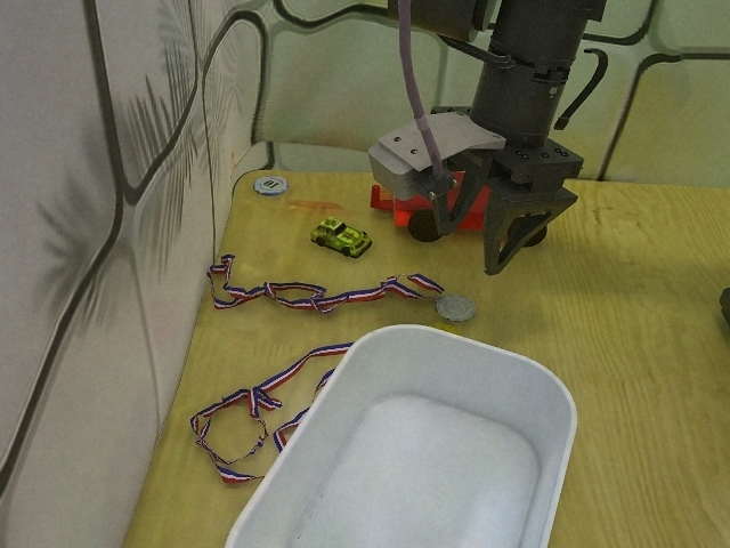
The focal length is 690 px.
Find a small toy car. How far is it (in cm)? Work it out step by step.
Pixel: (324, 234)
Opposite edges: (315, 226), (365, 250)
Apparent size = √((365 − 315)² + (250 − 226)²) = 55 px
Actual size ≈ 5.6 cm
Distance = focal length × actual size ÷ apparent size = 690 × 5.6 ÷ 55 = 70.3 cm
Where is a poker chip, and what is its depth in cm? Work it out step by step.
Pixel: (270, 184)
Opposite edges: (253, 186), (288, 186)
Apparent size = 288 − 253 = 35 px
Actual size ≈ 4.0 cm
Distance = focal length × actual size ÷ apparent size = 690 × 4.0 ÷ 35 = 78.9 cm
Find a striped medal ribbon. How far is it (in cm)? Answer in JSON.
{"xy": [337, 348], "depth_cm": 57.4}
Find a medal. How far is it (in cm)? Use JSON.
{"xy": [404, 291], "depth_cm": 62.5}
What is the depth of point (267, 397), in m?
0.53
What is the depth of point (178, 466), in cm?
48.4
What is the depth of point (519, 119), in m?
0.46
